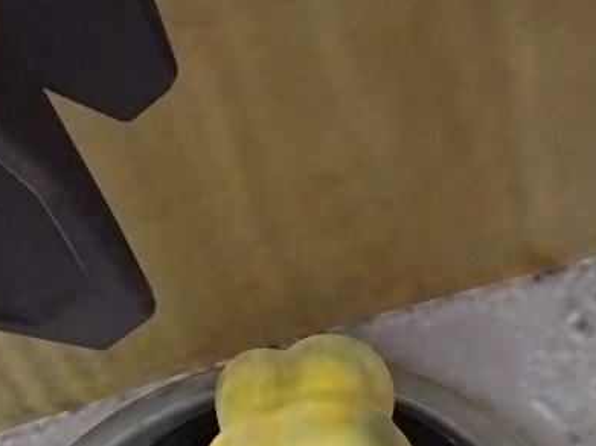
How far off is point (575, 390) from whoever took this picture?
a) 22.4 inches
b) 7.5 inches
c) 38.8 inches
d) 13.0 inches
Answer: a
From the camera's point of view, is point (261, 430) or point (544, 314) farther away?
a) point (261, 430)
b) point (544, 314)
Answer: b
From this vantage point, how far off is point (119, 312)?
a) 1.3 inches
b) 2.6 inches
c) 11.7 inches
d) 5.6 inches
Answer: c
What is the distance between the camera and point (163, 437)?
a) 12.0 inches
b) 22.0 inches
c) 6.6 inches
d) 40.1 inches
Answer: b
